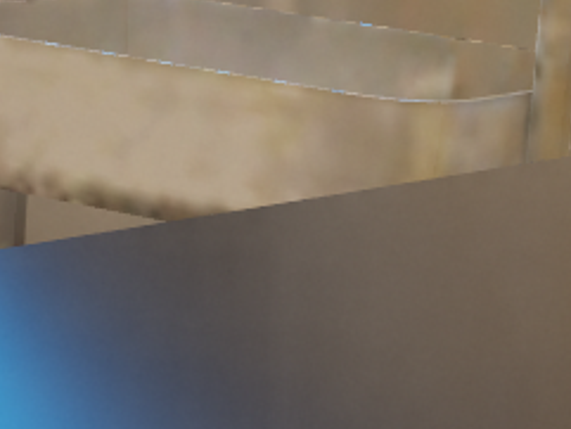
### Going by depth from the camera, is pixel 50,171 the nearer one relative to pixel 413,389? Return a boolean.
false

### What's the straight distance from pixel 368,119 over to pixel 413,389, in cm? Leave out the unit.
109.0

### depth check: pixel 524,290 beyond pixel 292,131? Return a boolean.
false

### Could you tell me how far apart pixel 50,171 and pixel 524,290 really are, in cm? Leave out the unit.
113.4

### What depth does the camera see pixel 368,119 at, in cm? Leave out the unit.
163.6

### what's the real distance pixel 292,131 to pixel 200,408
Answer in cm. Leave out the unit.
114.1

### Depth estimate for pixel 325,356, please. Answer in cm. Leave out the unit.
56.9

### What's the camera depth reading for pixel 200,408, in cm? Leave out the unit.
52.5

